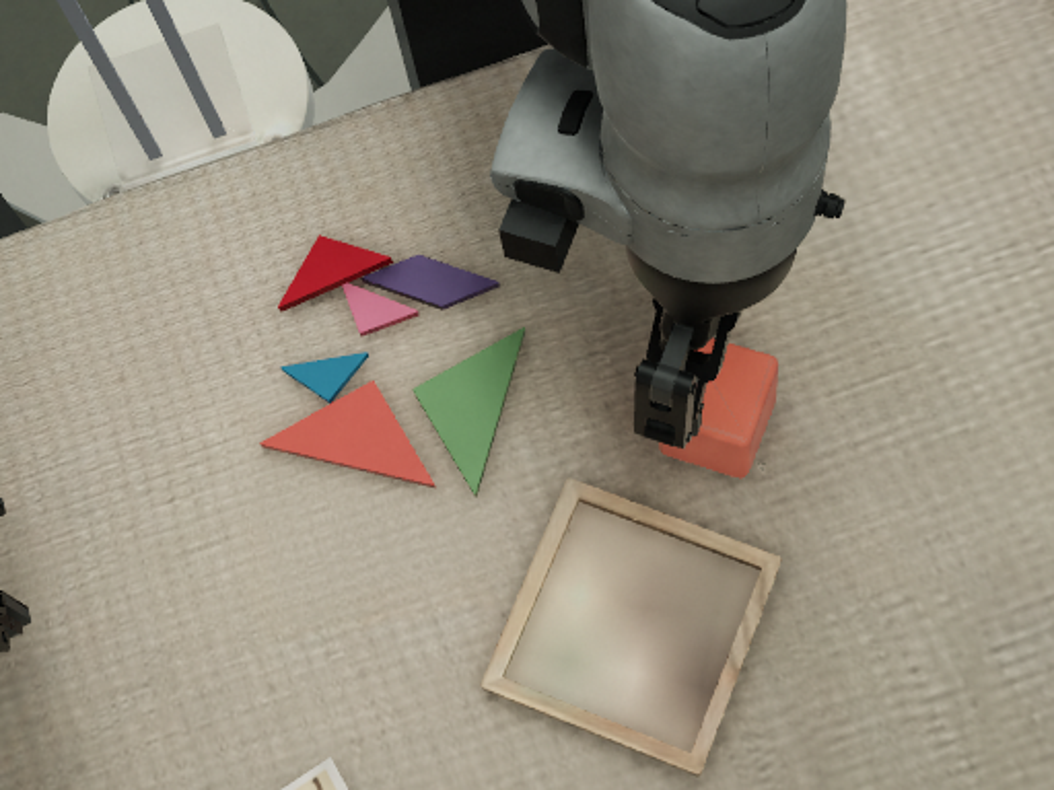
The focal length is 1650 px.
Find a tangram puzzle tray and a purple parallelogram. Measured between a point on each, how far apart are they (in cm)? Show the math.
Tangram puzzle tray: at (598, 601), depth: about 86.8 cm
Purple parallelogram: at (414, 278), depth: about 94.2 cm
Difference in the image plane: about 20.2 cm
Depth difference = 94.2 - 86.8 = 7.4 cm
Straight-line distance = sqrt(difference in the image plane^2 + depth difference^2) = sqrt(20.2^2 + 7.4^2) = 21.5 cm
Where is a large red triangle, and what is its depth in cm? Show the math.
Pixel: (371, 431)
Edge pixels: (347, 466), (367, 383)
Span in pixels = sqrt((367 - 347)^2 + (466 - 383)^2) = 85 px
Physical span: about 4.9 cm
Depth = focal length * physical span / span in pixels = 1650 * 4.9 / 85 = 95.1 cm
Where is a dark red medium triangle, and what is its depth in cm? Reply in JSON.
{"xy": [320, 268], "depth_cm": 94.6}
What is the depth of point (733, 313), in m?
0.736
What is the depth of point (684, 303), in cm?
70.0
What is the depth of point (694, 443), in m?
0.862
